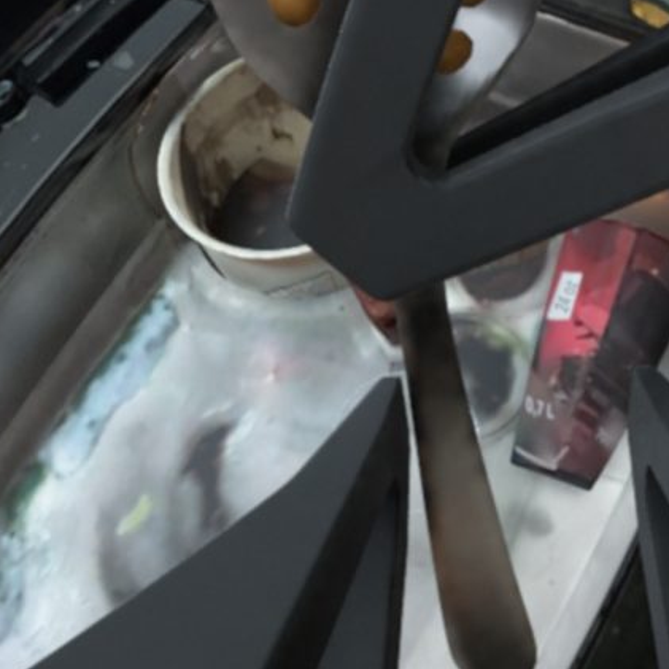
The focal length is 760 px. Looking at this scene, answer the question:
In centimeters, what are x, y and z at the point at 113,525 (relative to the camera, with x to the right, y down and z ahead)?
(-12.8, 11.2, 41.9)

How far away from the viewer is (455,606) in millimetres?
117

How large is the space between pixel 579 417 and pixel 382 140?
1.093ft

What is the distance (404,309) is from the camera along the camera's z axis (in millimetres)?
85

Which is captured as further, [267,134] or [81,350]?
[267,134]

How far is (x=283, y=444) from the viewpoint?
41.9 cm

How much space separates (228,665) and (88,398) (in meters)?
0.426

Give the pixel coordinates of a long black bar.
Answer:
(64, 56)

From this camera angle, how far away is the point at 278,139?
20.70 inches

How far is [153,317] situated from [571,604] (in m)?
0.291

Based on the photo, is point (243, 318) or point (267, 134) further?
point (267, 134)

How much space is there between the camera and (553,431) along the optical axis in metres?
0.378

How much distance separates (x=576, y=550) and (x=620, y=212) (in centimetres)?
20.5

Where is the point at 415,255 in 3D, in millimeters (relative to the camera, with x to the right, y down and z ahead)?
(8, -8, 77)

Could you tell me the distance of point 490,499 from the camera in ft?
0.329

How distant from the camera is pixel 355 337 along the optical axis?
0.435 m

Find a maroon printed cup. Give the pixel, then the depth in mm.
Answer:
(579,409), 377 mm

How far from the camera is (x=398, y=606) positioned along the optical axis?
0.332ft
